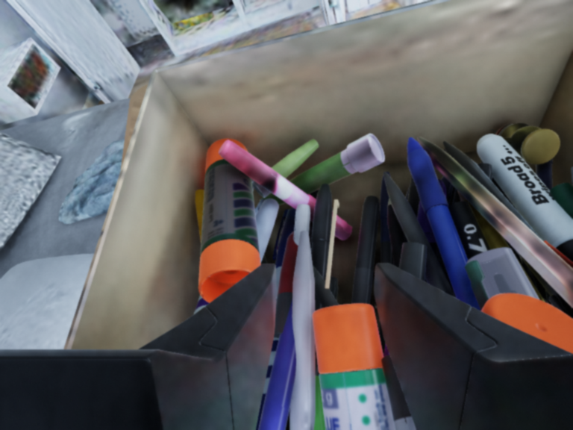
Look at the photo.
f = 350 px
d(the long thin shiny strip at pixel (526, 242), the round flat disc at pixel (533, 151)) (m): 0.066
the pens at pixel (352, 163) range from camera (m): 0.185
the round flat disc at pixel (533, 151) distance to camera (m): 0.169
farther from camera (the long thin shiny strip at pixel (526, 242) vs the point at (198, 78)): point at (198, 78)
